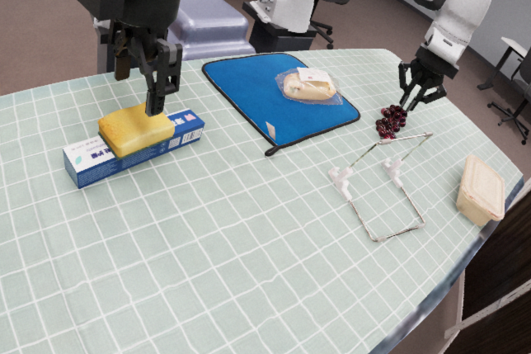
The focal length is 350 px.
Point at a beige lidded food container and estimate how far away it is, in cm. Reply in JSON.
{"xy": [467, 202], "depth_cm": 64.5}
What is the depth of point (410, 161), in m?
0.739
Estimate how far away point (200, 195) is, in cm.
51.7
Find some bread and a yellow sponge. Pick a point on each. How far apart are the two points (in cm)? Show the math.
Bread: pixel (321, 87), depth ≈ 73.7 cm
Yellow sponge: pixel (128, 125), depth ≈ 46.2 cm
Gap across the image ≈ 34.3 cm
Depth gap = 73.7 - 46.2 = 27.5 cm
Distance = √(gap across the image² + depth gap²) = √(34.3² + 27.5²) = 44.0 cm
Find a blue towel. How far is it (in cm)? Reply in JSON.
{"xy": [253, 78], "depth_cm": 77.0}
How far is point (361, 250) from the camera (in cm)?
52.9
